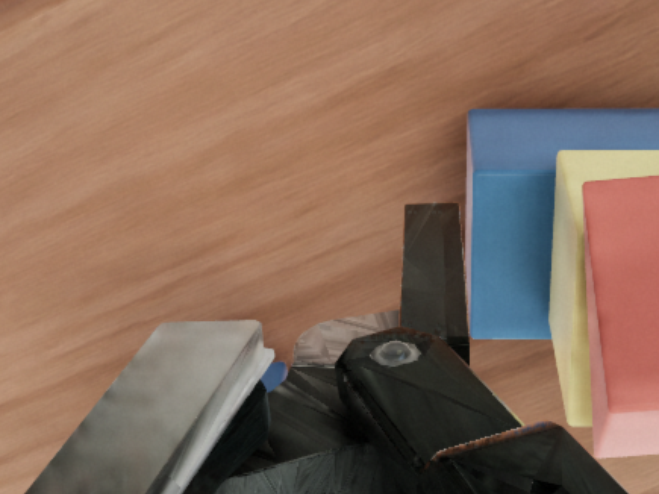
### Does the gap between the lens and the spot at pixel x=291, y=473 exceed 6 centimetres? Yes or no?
yes

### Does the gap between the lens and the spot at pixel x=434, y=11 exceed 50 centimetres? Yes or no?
no

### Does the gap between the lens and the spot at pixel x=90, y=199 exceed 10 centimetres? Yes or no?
yes

